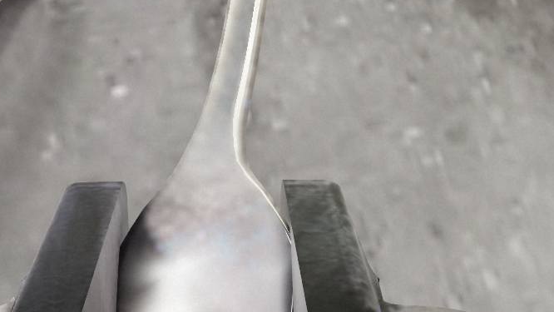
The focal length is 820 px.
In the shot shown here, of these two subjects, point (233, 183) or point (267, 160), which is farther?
point (267, 160)

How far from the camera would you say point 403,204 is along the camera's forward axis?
0.177m

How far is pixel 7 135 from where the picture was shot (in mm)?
174

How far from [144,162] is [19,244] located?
3.1 cm

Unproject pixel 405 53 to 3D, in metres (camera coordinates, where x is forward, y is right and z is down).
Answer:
(0.190, 0.029, -0.023)

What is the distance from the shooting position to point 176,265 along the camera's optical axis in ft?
0.296

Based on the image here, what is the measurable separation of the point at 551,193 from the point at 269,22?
72mm

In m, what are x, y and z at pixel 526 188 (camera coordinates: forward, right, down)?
(0.181, 0.053, 0.007)

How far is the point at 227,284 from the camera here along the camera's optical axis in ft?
0.286

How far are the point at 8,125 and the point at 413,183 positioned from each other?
0.088 m

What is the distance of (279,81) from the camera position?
184 mm

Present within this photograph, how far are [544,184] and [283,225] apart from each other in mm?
109

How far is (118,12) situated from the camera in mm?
187

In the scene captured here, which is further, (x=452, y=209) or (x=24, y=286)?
(x=452, y=209)

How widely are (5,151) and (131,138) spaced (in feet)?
0.088

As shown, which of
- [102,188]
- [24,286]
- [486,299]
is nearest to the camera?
[24,286]

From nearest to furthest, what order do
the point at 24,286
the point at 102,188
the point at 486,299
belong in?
the point at 24,286, the point at 102,188, the point at 486,299

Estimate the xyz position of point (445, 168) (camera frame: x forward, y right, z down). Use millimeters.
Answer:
(180, 36, 3)

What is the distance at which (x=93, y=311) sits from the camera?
0.076m

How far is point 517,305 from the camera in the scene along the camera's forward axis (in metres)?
0.171

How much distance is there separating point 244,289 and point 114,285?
0.59 inches

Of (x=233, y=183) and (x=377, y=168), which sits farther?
(x=377, y=168)

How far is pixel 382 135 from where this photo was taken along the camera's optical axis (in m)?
0.182
